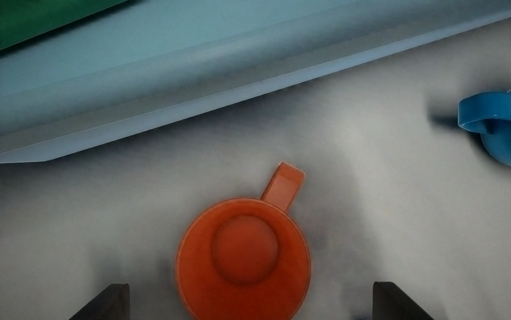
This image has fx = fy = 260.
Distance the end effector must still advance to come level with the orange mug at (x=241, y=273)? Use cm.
The orange mug at (x=241, y=273): 3.5 cm.

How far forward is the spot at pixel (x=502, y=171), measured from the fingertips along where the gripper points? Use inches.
Close to 1.8 in.

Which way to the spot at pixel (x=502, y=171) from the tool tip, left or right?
Right, I think.

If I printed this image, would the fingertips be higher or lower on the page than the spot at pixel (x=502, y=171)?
The fingertips are lower in the image.

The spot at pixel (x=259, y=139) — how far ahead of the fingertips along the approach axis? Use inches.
Looks like 1.9 in.

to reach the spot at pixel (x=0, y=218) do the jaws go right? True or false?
False

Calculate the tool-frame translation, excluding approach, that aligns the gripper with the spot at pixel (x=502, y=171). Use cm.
You'd move 14.3 cm right and 4.5 cm up.

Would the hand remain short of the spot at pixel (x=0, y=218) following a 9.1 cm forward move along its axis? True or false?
False

